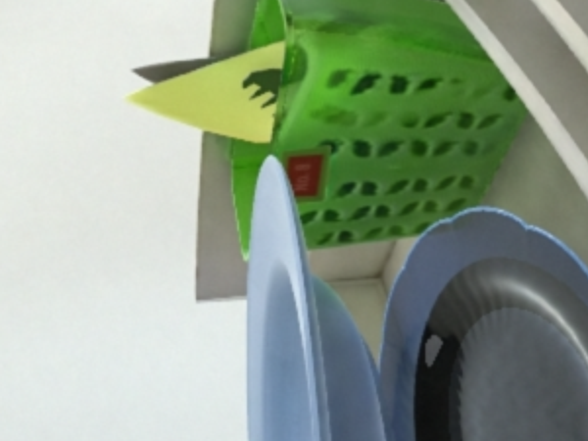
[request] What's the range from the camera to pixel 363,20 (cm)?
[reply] It's 26.5 cm away.
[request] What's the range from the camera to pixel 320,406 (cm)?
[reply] It's 10.7 cm away.
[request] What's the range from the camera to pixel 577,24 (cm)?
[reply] It's 17.2 cm away.
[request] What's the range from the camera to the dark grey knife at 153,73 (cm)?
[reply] It's 34.5 cm away.
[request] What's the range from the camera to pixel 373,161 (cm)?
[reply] It's 31.0 cm away.
